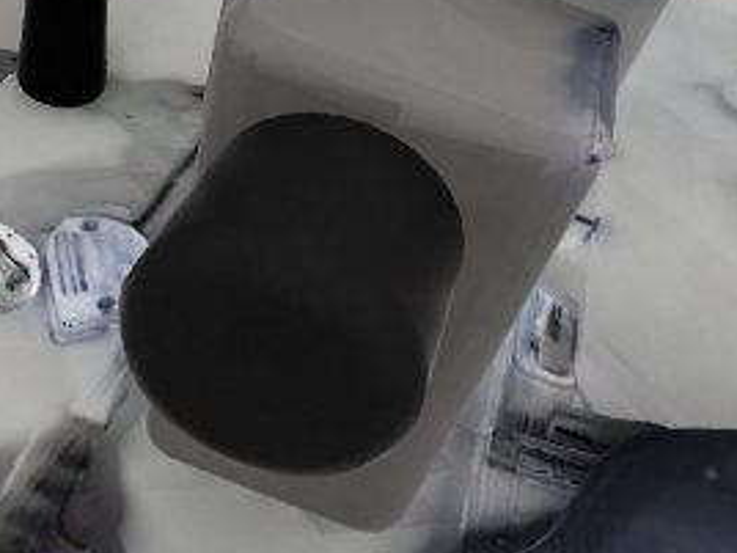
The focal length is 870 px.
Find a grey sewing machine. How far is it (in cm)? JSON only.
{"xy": [372, 210], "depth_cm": 18.7}
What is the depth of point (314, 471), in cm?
19.9
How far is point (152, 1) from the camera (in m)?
0.559
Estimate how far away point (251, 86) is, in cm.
21.2
